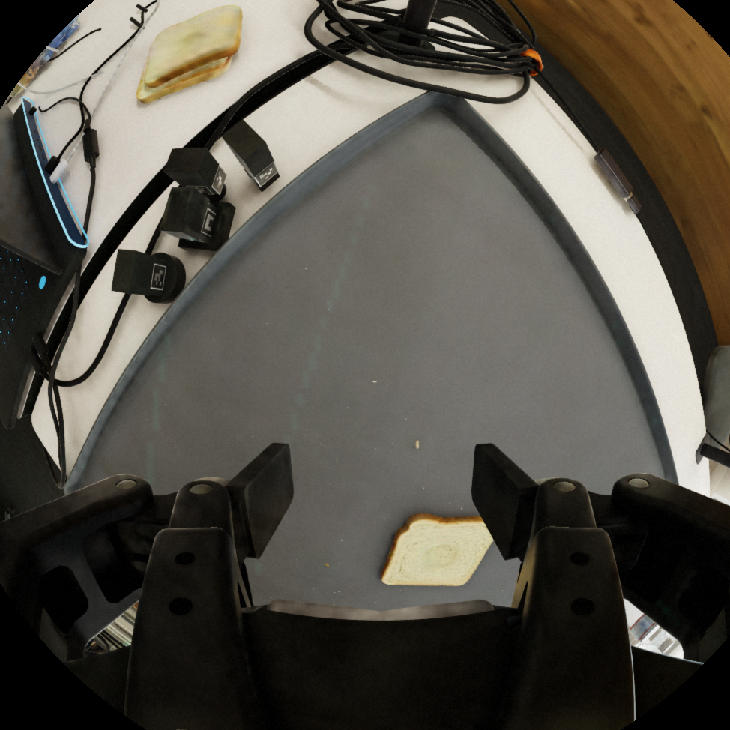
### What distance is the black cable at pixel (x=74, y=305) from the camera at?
19.4 centimetres

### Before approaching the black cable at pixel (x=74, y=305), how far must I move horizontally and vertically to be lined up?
Left: 30.2 centimetres and up: 8.2 centimetres

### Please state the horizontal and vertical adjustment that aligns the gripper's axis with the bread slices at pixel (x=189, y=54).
Left: 19.2 centimetres and up: 33.1 centimetres

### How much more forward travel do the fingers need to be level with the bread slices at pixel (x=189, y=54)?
6.6 centimetres

